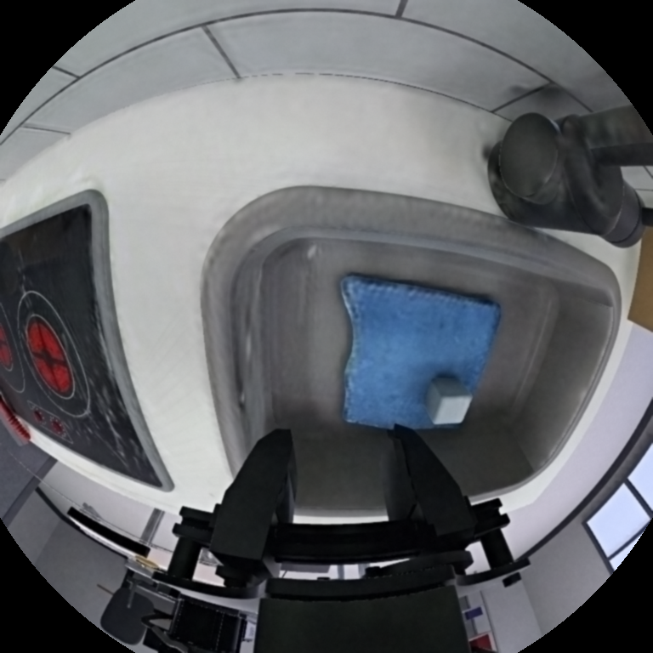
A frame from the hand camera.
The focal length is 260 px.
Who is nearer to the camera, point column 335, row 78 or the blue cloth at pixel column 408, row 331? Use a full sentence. Looking at point column 335, row 78 and the blue cloth at pixel column 408, row 331, the camera sits closer to point column 335, row 78.
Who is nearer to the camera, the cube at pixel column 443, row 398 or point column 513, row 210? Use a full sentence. Looking at the cube at pixel column 443, row 398 and point column 513, row 210, the camera sits closer to point column 513, row 210.
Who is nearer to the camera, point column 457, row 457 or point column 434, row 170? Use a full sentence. Looking at point column 457, row 457 and point column 434, row 170, the camera sits closer to point column 434, row 170.
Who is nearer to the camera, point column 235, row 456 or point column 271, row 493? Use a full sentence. Looking at point column 235, row 456 and point column 271, row 493, the camera sits closer to point column 271, row 493.
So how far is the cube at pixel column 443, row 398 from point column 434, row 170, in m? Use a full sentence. The Euclidean distance from the cube at pixel column 443, row 398 to point column 434, row 170 measures 0.132m.
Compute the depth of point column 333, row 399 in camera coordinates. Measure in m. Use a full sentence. The distance from the camera to point column 333, row 399 is 0.187m.
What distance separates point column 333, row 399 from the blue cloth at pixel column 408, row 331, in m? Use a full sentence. In the real scene, point column 333, row 399 and the blue cloth at pixel column 408, row 331 are separated by 0.074m, point to point.
